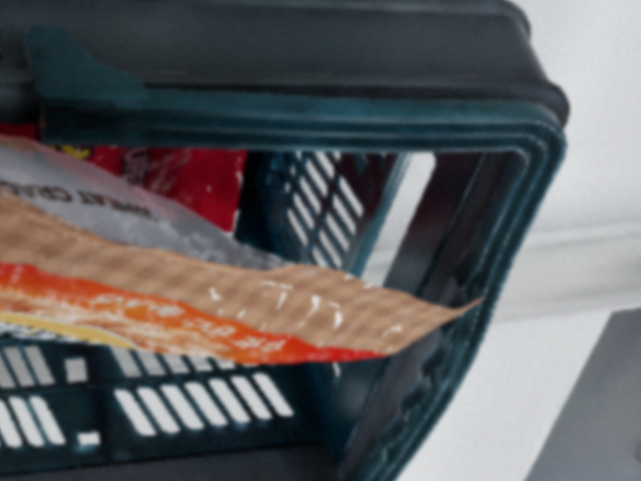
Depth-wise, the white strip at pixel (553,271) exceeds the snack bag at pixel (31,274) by 36.3 centimetres.
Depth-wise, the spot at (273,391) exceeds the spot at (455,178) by 32.9 centimetres.
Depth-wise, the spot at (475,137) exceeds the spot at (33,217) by 7.0 centimetres.
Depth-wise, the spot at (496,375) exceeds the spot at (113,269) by 46.8 centimetres.
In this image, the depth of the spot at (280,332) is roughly 28.1 centimetres.
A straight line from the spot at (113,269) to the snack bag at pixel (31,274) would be 1.5 centimetres long.
